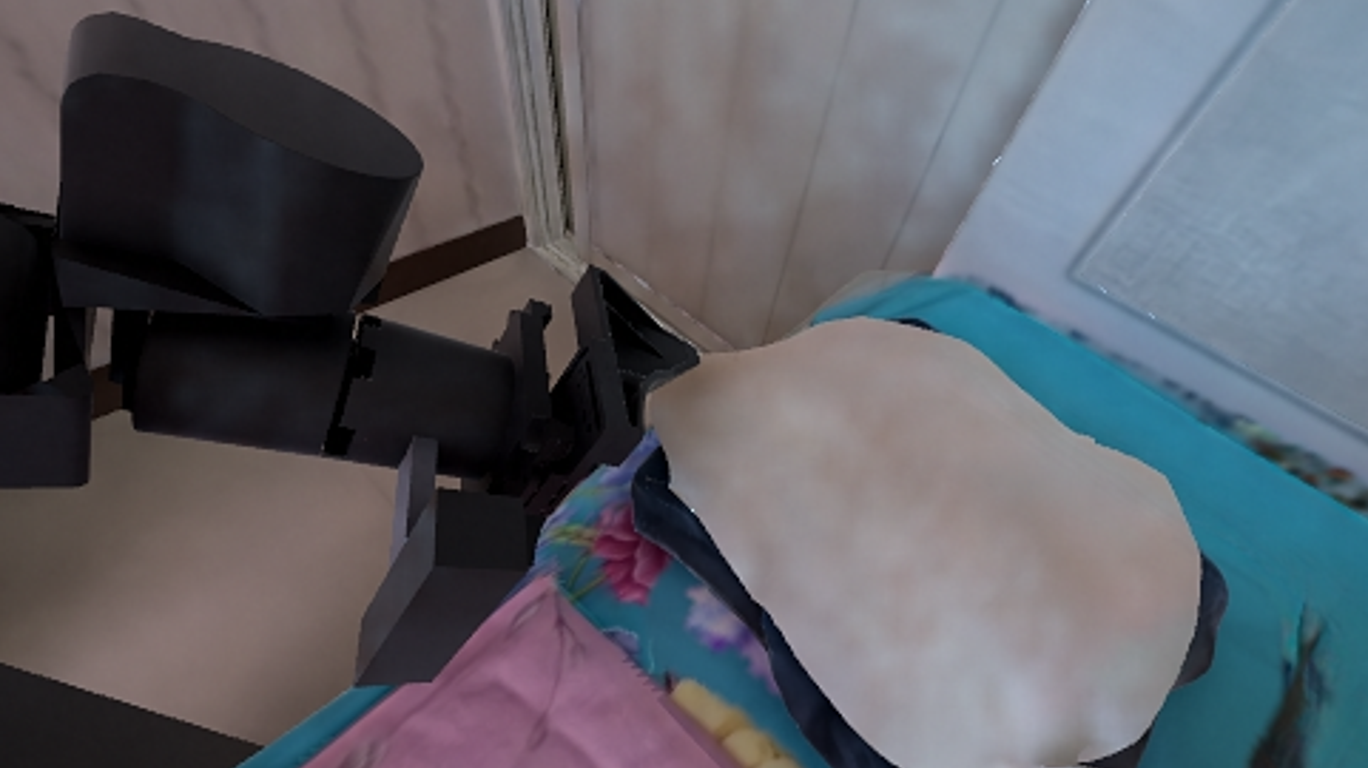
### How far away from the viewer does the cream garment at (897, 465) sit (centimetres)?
24.3 cm.

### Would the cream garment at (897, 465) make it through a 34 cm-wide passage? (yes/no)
Yes.

